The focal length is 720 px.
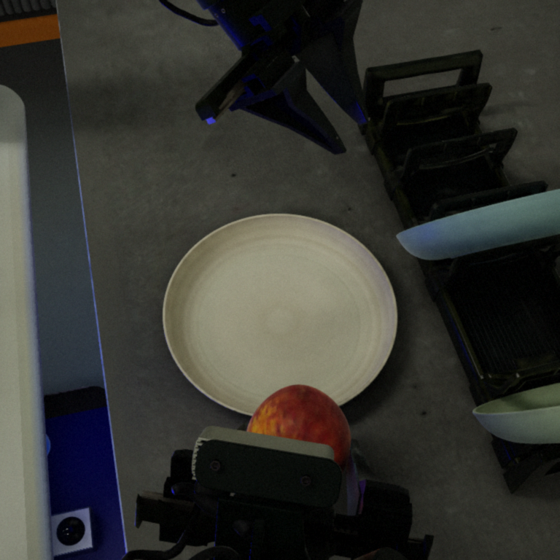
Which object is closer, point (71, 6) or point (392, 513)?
point (392, 513)

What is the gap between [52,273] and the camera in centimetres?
153.4

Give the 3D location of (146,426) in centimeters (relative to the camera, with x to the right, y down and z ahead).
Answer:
(-10.8, 11.8, 58.0)

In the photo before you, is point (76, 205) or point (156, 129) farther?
point (76, 205)

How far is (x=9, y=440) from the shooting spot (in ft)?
1.867

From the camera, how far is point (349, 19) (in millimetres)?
471

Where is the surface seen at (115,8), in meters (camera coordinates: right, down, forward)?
(-0.194, -0.320, 0.847)

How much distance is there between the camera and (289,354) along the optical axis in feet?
2.000

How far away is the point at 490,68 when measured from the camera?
803 millimetres

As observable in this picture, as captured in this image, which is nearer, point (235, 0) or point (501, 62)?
point (235, 0)

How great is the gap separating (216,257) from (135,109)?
0.216 meters

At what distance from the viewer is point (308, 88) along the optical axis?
78.2 centimetres

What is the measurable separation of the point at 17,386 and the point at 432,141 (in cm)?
45.9

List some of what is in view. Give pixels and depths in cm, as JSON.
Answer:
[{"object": "green plate", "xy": [529, 414], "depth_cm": 43.8}, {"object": "blue plate", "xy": [471, 234], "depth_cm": 50.3}, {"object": "black plate rack", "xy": [421, 177], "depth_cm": 70.6}, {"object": "white plate", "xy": [251, 330], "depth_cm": 62.1}]

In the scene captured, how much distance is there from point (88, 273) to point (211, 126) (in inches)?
34.08

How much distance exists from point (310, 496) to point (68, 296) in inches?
49.51

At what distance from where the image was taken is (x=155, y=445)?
0.572 m

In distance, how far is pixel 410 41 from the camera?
82.5 cm
